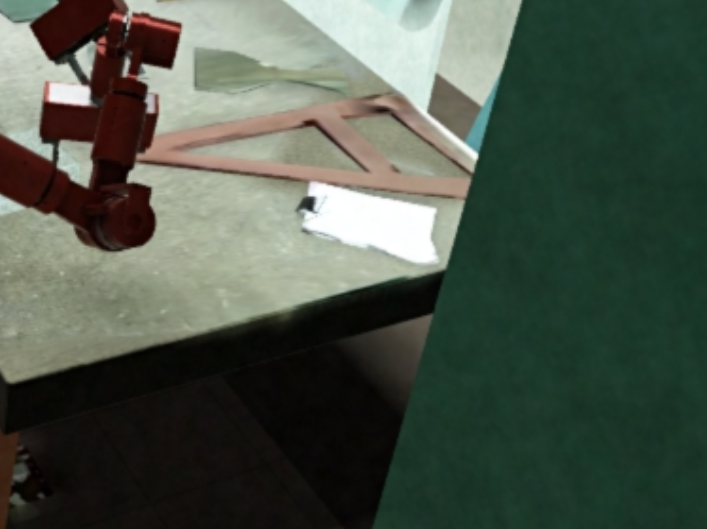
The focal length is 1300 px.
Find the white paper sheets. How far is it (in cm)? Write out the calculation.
Pixel: (382, 235)
Opposite edges: (296, 208), (428, 237)
Span in pixels = sqrt((428 - 296)^2 + (237 - 208)^2) = 135 px
Real span: about 23.2 cm
Distance from the camera = focal length * real span / span in pixels = 1300 * 23.2 / 135 = 223.4 cm
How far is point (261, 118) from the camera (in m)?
2.509
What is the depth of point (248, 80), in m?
2.642
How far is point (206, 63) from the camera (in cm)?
268.0
